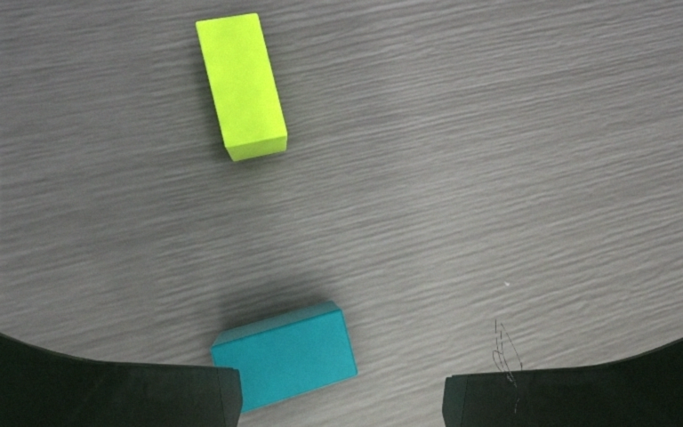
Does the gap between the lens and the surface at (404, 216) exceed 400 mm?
nope
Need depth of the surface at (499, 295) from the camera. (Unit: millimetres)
The surface at (499, 295) sits about 189 mm away.
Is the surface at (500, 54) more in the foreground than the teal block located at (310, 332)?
nope
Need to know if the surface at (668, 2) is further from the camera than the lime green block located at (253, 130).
yep
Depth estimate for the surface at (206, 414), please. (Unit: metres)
The surface at (206, 414) sits about 0.078 m away.
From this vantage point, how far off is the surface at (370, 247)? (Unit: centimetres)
Roughly 18.1 cm from the viewpoint.
